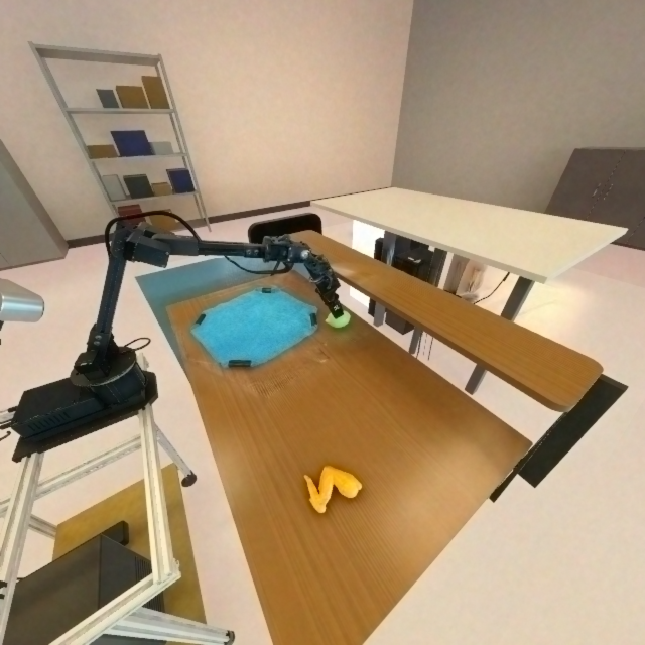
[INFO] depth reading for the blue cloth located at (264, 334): 62.8 cm
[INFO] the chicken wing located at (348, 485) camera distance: 33.8 cm
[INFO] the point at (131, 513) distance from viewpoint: 79.9 cm
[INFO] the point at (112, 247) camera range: 38.6 cm
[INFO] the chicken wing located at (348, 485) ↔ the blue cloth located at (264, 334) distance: 38.9 cm
